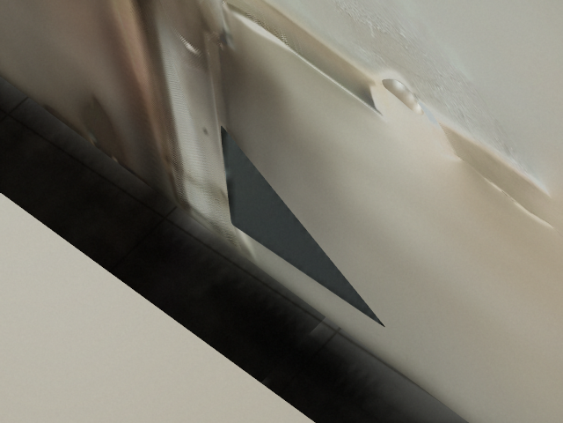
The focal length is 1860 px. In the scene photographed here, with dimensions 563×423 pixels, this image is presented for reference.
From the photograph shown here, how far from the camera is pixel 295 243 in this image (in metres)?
3.358

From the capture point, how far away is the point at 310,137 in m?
3.050

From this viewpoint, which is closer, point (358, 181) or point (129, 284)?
point (358, 181)

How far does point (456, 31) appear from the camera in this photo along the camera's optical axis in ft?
8.329

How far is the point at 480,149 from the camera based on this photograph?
106.16 inches

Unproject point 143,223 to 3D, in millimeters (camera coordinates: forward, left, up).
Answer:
(3627, 269, -23)

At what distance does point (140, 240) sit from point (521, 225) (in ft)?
3.466

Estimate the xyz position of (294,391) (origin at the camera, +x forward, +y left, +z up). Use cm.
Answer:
(339.0, -2.3, -32.8)

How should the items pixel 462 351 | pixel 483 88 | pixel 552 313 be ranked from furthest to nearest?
pixel 462 351, pixel 552 313, pixel 483 88

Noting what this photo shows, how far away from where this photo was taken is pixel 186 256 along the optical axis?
11.733 feet

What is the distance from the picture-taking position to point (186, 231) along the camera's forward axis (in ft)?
11.850

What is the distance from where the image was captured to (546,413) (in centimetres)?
309.8

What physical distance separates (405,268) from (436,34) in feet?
2.089

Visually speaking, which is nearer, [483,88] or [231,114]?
[483,88]

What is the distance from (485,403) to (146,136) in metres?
0.827

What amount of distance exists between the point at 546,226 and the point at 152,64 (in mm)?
900

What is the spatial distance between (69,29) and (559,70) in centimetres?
128.6

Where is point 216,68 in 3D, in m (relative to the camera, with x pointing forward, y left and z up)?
(3.129, 0.109, 0.241)

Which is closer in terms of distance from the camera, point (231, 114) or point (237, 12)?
point (237, 12)

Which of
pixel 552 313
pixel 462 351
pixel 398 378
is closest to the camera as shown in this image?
pixel 552 313

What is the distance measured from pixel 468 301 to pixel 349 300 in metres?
0.367

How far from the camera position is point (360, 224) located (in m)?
3.130

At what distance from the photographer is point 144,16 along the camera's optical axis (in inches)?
125.79
